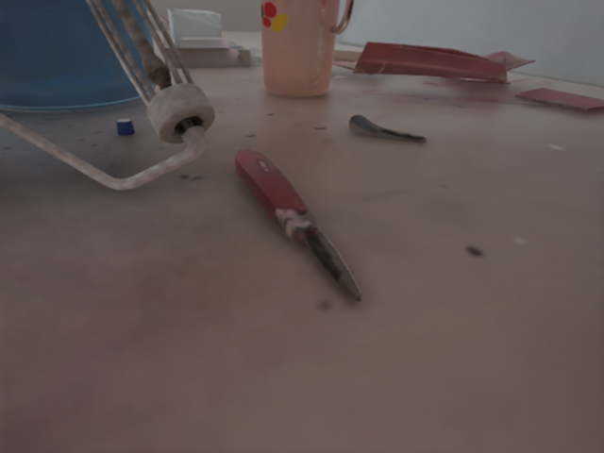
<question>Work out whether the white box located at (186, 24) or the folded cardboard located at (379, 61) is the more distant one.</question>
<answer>The white box.</answer>
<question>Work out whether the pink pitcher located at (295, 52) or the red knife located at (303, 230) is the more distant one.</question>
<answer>The pink pitcher.</answer>
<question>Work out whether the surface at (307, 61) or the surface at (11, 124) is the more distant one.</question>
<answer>The surface at (307, 61).</answer>
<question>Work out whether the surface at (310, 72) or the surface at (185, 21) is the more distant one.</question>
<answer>The surface at (185, 21).</answer>
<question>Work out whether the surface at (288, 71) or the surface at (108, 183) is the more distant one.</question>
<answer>The surface at (288, 71).</answer>
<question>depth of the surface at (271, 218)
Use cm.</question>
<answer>28.6 cm.</answer>
